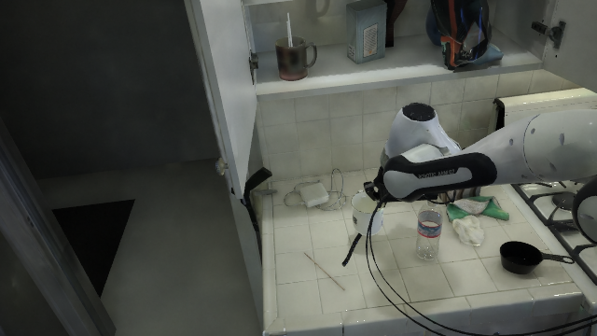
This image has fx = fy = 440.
How wide is the brown mug at <292, 63> where the fingers would close on it? I need it in centimeters.
Answer:
~9.9 cm
What's the camera depth reading for the brown mug at <292, 63>? I need it in centimeters.
Answer:
~107.1 cm
